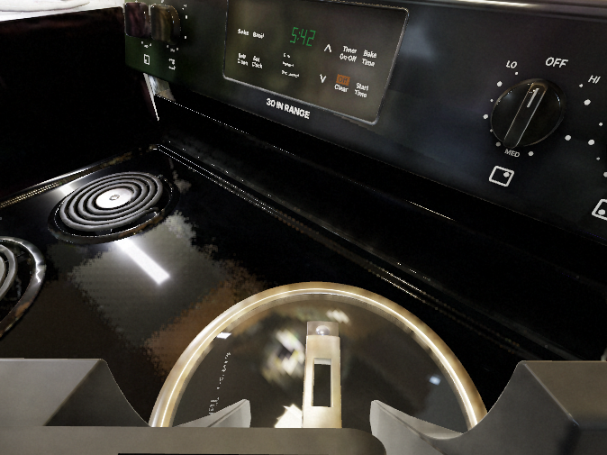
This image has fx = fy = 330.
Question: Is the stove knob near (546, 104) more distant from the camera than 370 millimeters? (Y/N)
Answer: N

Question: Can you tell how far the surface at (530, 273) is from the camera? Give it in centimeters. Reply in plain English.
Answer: Measured from the camera, the surface at (530, 273) is 31.6 centimeters away.

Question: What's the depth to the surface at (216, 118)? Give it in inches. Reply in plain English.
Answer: In camera coordinates, the surface at (216, 118) has a depth of 21.5 inches.

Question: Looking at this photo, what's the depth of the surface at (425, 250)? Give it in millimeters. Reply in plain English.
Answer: The surface at (425, 250) appears at a camera distance of 384 millimeters.

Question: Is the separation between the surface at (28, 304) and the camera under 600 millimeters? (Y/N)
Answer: Y

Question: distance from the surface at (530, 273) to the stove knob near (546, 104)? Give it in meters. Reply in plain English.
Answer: Taking depth into account, the surface at (530, 273) and the stove knob near (546, 104) are 0.164 meters apart.

